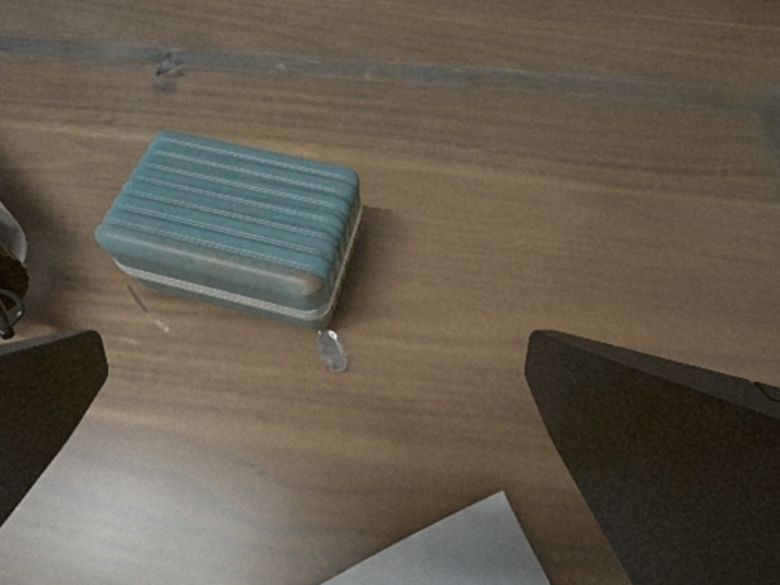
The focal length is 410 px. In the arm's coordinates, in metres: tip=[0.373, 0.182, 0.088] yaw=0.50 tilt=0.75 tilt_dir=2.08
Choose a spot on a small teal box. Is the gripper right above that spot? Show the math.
Small teal box: at (272, 221)
Going straight down, the gripper lands at: (341, 433)
Error right in the picture ≈ -0.031 m
Error up in the picture ≈ 0.085 m
Picture right, in the arm's axes = (cos(yaw), sin(yaw)) = (cos(0.50), sin(0.50)) = (0.878, 0.479)
Picture up, in the arm's axes = (-sin(yaw), cos(yaw)) = (-0.479, 0.878)
Move = error right * picture right + error up * picture up = -0.031 * (0.878, 0.479) + 0.085 * (-0.479, 0.878) = (-0.068, 0.060) m
Goal = tip + move = (0.373, 0.182) + (-0.068, 0.060) = (0.305, 0.242) m
Length of the move = sqrt((-0.068)^2 + 0.060^2) = 0.091 m
Lined up (within 0.02 m)? 0.091 >= 0.02, so no
